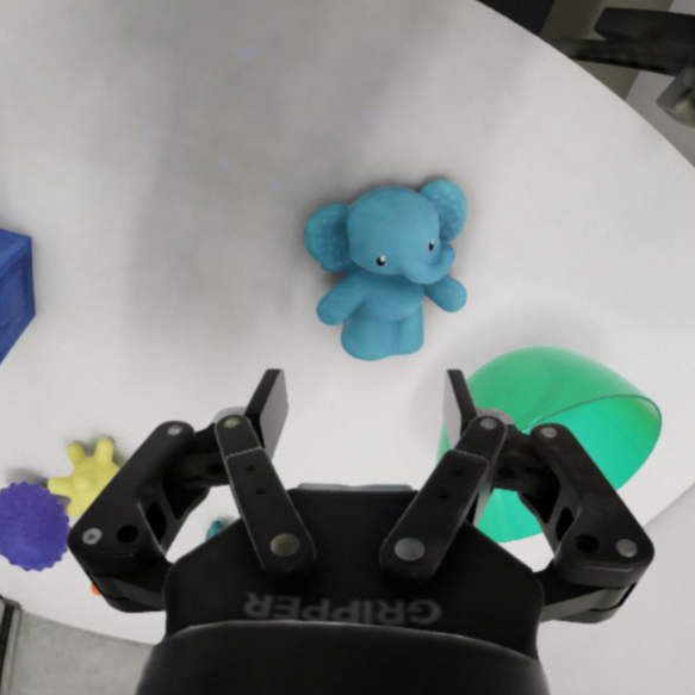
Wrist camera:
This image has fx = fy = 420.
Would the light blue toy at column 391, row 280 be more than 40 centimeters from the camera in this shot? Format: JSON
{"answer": false}

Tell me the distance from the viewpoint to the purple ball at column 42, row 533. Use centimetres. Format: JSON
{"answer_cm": 26.7}

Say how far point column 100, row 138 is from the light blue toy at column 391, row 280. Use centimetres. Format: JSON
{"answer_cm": 15.5}

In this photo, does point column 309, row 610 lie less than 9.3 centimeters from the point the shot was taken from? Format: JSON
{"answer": true}

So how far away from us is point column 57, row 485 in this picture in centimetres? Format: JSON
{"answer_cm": 24.0}

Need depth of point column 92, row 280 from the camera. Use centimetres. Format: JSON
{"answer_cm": 19.8}

